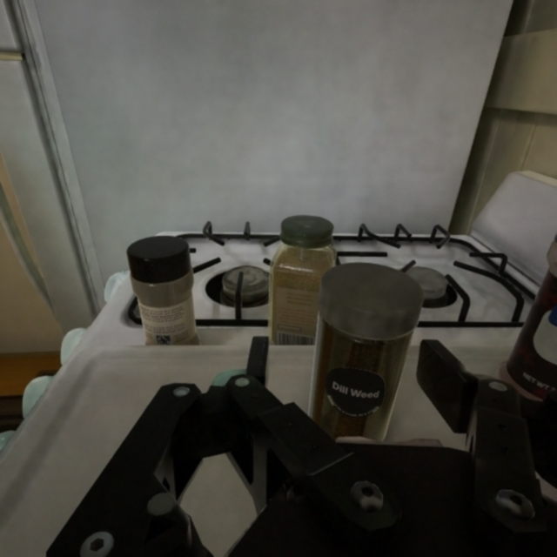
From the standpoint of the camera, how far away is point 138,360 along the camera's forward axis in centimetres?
23.9

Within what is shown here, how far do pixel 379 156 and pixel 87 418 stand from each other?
530 mm

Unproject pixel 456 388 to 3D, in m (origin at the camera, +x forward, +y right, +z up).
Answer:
(0.127, 0.065, -0.040)

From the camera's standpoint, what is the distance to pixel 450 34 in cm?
48.8

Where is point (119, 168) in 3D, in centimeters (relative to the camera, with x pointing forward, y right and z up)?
(54.4, -24.7, 17.1)

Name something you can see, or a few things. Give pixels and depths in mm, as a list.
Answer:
- black lidded small jar [160, 309]: 258 mm
- burner grate [486, 258]: 496 mm
- white refrigerator [20, 163]: 528 mm

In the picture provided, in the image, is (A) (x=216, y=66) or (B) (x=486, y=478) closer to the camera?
(B) (x=486, y=478)

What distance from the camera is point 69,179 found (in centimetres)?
54.7

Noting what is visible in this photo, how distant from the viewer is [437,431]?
7.74 inches

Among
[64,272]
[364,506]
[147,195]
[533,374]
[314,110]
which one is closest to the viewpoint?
[364,506]

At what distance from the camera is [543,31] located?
48.6cm

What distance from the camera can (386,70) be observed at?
504 millimetres

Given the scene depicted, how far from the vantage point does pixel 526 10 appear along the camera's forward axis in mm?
538

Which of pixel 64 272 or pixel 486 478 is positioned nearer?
pixel 486 478

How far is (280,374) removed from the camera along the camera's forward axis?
23.1cm

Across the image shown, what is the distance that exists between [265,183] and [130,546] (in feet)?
1.796

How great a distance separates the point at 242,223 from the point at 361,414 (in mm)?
476

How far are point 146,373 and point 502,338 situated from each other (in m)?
0.323
